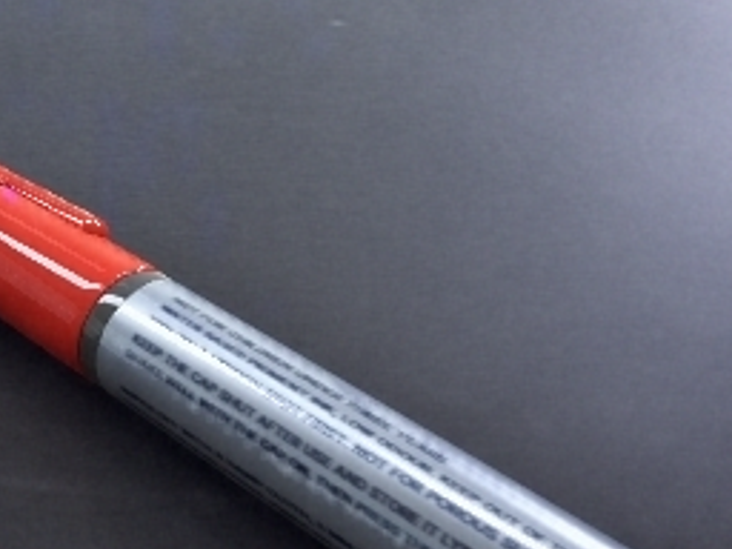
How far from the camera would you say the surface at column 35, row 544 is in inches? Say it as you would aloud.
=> Seven inches.
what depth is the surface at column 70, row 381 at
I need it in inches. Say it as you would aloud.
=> Eight inches.
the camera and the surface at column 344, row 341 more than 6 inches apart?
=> Yes.
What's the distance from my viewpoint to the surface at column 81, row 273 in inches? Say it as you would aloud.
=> Eight inches.
